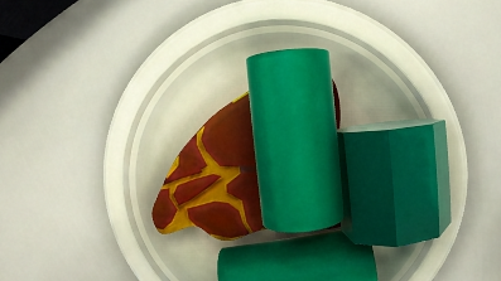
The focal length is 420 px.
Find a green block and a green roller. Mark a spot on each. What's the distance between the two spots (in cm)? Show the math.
Green block: at (398, 155), depth ≈ 13.1 cm
Green roller: at (284, 121), depth ≈ 13.3 cm
Difference across the image ≈ 3.8 cm
Depth difference = 13.3 - 13.1 = 0.2 cm
Total distance = sqrt(difference across the image^2 + depth difference^2) = sqrt(3.8^2 + 0.2^2) = 3.8 cm
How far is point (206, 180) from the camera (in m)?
0.162
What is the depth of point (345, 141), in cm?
13.9
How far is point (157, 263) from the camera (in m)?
0.168
